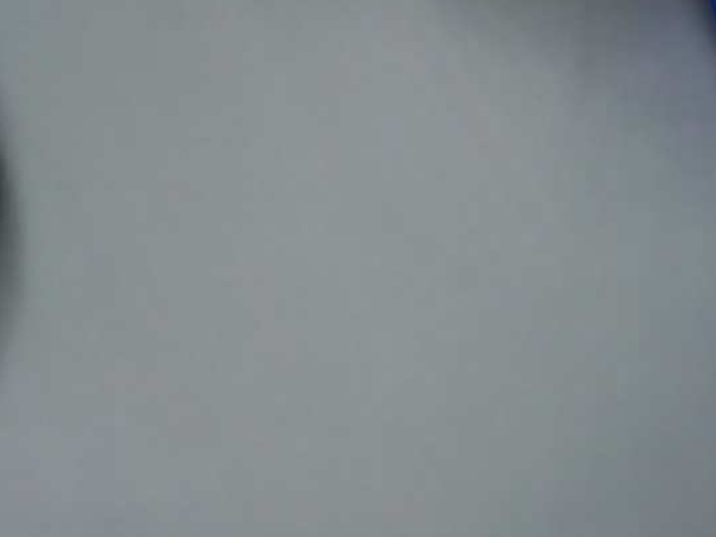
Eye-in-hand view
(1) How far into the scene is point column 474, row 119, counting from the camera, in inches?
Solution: 9.2in
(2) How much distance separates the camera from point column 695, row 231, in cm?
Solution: 23.6cm
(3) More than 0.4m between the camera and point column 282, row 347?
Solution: No
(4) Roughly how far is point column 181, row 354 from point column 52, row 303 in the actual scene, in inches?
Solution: 1.0in
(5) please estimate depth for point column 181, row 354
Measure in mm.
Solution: 203mm
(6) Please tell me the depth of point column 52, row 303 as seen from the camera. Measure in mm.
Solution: 201mm
